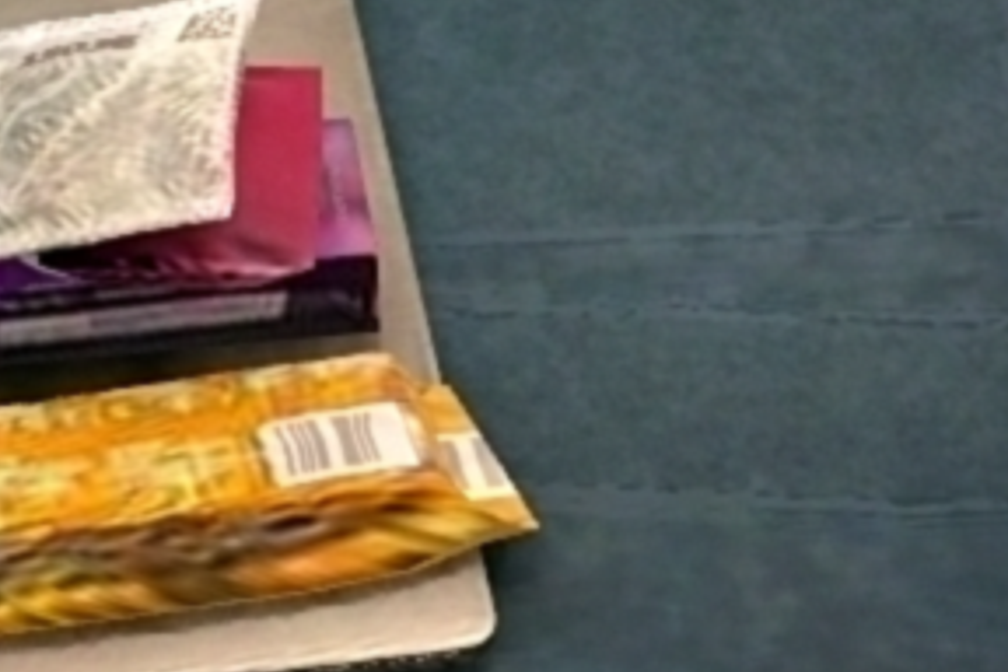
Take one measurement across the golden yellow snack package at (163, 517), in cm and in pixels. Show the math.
Actual span ≈ 6.6 cm
Edges: (145, 385), (177, 612)
Span in the image = sqrt((177 - 145)^2 + (612 - 385)^2) = 229 px
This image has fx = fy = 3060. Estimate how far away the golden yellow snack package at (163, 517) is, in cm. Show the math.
Depth = focal length * actual span / span in the image = 3060 * 6.6 / 229 = 88.2 cm
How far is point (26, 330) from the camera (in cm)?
92.5
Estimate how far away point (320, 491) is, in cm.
86.1
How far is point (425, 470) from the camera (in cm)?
86.9
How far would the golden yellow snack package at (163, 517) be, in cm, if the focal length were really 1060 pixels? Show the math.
Depth = focal length * actual span / span in the image = 1060 * 6.6 / 229 = 30.6 cm
